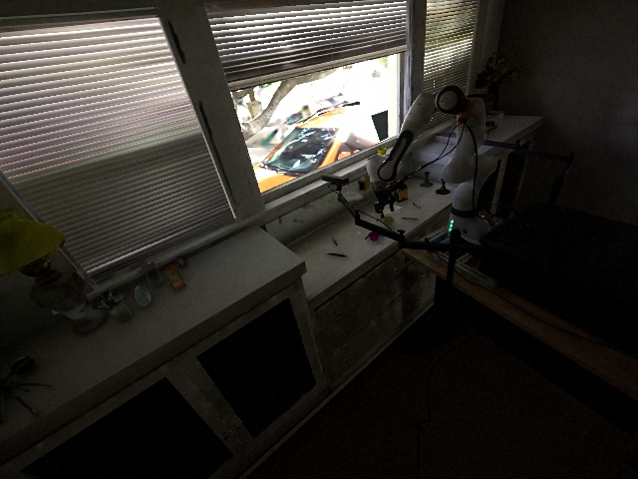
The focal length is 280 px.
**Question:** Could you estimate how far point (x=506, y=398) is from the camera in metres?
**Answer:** 1.57

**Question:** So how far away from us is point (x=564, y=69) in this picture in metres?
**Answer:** 2.01

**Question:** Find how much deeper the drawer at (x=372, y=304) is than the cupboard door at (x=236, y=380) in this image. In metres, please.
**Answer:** 0.41

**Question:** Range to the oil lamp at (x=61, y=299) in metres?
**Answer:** 0.90

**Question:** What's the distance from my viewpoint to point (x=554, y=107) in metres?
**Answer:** 2.15

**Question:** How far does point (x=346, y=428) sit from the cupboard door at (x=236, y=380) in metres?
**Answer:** 0.78

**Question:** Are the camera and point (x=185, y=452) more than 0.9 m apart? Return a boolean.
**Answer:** True

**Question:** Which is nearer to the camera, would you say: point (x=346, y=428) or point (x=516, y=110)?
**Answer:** point (x=346, y=428)

